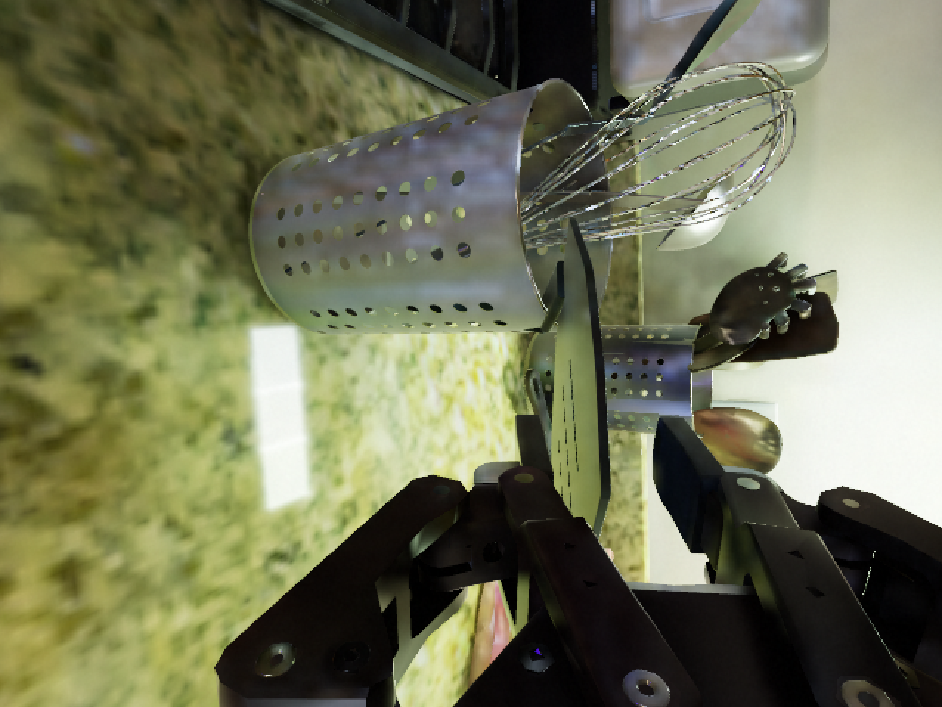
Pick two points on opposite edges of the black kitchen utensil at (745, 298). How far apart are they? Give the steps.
Physical span ≈ 6.4 cm
Edge pixels: (734, 277), (766, 338)
Span in pixels = √((766 − 734)² + (338 − 277)²) = 69 px
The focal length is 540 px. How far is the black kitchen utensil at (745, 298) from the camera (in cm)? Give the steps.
Distance from the camera = focal length × physical span ÷ span in pixels = 540 × 6.4 ÷ 69 = 50.1 cm
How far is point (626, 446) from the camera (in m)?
0.68
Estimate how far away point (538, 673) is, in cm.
7.3
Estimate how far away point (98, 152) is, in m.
0.25
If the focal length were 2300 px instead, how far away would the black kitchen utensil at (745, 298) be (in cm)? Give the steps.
Distance from the camera = focal length × physical span ÷ span in pixels = 2300 × 6.4 ÷ 69 = 213.3 cm
